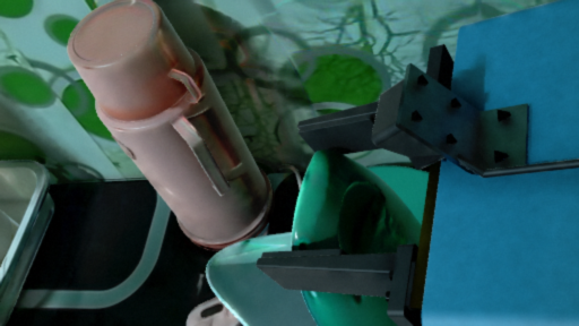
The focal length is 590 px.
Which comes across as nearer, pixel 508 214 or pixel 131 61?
pixel 508 214

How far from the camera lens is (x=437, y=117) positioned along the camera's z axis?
0.662 feet

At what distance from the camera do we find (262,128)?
65.5 cm

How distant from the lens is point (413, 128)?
7.61 inches

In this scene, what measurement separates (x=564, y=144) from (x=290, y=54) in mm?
388

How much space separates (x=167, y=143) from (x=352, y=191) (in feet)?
0.867

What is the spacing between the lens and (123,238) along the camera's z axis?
0.715 m

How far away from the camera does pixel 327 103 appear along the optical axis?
1.995 feet

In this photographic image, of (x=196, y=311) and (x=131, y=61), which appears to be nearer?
(x=131, y=61)

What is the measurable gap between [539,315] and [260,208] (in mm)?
505

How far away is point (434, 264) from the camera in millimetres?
192

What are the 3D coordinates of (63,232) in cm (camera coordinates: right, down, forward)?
(-28.6, 8.8, 74.3)

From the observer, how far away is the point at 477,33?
0.800 feet

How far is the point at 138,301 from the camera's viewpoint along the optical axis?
65.8cm

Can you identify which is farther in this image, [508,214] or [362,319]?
[362,319]

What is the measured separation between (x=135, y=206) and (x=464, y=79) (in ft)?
1.895

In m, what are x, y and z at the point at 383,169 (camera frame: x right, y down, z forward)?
(0.105, 0.007, 0.652)
